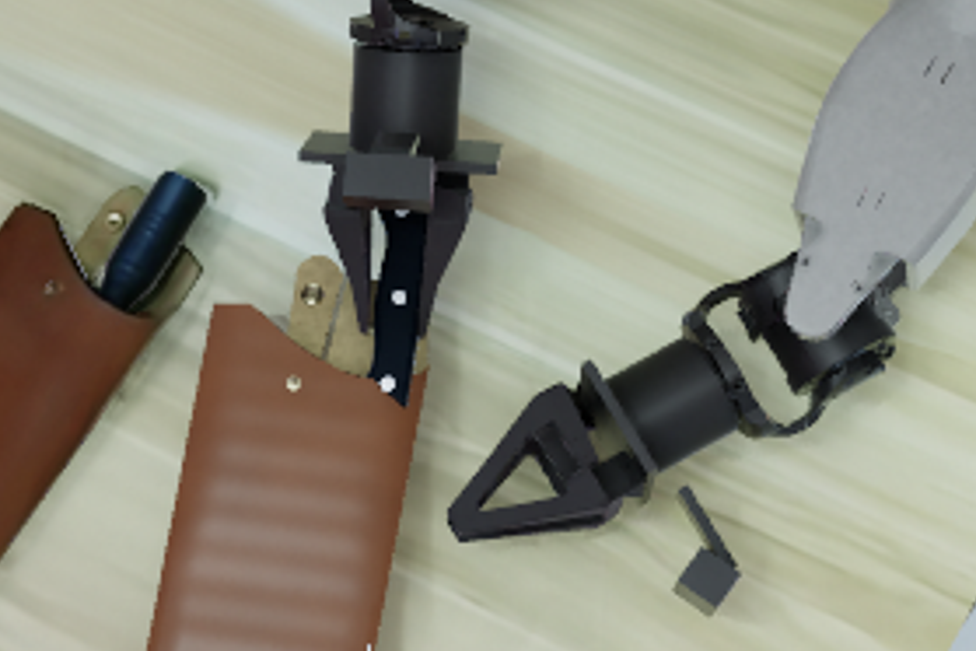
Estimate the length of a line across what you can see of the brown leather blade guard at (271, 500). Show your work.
Physical size: about 11.9 cm
Edge pixels: (178, 483), (398, 525)
Size in the image = sqrt((398 - 178)^2 + (525 - 483)^2) = 224 px
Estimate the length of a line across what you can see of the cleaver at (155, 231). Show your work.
Physical size: about 8.4 cm
Edge pixels: (111, 302), (189, 178)
Size in the image = sqrt((189 - 111)^2 + (302 - 178)^2) = 146 px
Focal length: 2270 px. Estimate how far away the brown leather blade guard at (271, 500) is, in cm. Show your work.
Distance = focal length * physical size / size in the image = 2270 * 11.9 / 224 = 120.6 cm
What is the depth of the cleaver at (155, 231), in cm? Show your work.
Distance = focal length * physical size / size in the image = 2270 * 8.4 / 146 = 130.6 cm
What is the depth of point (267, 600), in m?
1.19
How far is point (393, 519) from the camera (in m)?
1.19
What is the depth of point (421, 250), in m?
1.22
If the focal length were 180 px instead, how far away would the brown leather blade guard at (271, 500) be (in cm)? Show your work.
Distance = focal length * physical size / size in the image = 180 * 11.9 / 224 = 9.6 cm
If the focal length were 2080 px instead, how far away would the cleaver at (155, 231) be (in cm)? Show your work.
Distance = focal length * physical size / size in the image = 2080 * 8.4 / 146 = 119.7 cm
